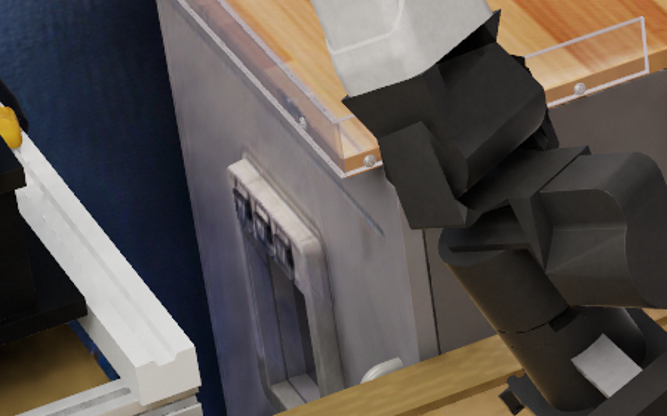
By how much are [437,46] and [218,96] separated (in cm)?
54.2

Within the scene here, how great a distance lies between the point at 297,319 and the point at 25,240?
0.258 meters

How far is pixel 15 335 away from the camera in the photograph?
2.153 m

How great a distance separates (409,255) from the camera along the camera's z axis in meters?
2.146

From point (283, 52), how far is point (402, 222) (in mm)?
131

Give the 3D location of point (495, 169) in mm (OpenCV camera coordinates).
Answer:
(77, -18, 1908)

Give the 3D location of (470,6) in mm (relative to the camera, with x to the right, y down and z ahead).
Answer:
(64, -94, 1872)

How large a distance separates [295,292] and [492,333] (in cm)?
24.7

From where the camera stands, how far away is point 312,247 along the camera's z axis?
2279 mm

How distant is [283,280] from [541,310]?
52.1 cm

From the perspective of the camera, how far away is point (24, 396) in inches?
86.69

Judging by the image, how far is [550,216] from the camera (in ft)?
6.109

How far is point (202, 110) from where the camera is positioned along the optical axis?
7.959 feet

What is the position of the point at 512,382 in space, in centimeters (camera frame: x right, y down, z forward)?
(8.8, 8.6, 198.6)

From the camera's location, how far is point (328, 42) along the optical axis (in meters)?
1.878

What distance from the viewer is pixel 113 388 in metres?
2.151

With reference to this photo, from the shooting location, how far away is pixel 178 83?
245.6 cm
